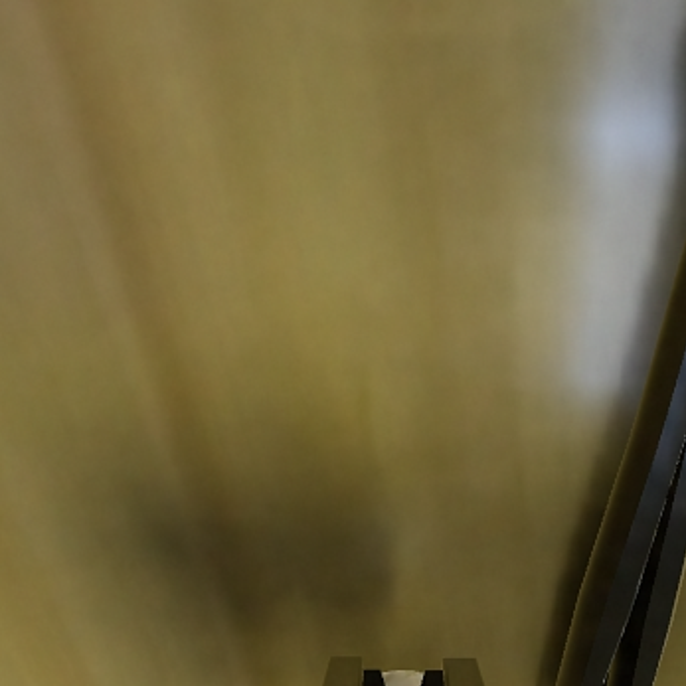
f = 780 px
farthest of the surface at (x=568, y=271) and the surface at (x=174, y=596): surface at (x=174, y=596)
depth at the surface at (x=58, y=424) (cm): 9.6
viewer distance to the surface at (x=681, y=641) (cm): 11.2
depth of the black tweezers @ (x=619, y=600) (cm): 9.7
distance from camera to the surface at (x=540, y=412) (cm): 9.4
